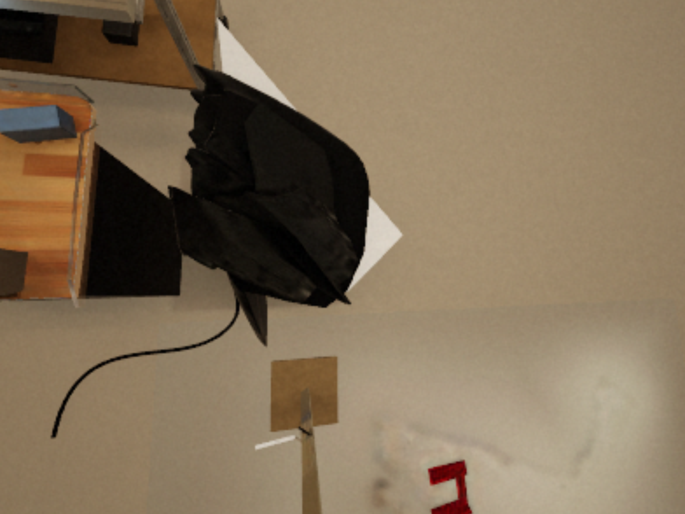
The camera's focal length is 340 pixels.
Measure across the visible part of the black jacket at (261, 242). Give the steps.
Physical size: about 33.3 cm
Opposite edges: (246, 317), (289, 106)
Apparent size = sqrt((289 - 246)^2 + (317 - 106)^2) = 215 px
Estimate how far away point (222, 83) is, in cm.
48.3
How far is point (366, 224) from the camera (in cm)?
54.4
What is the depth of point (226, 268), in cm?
43.2
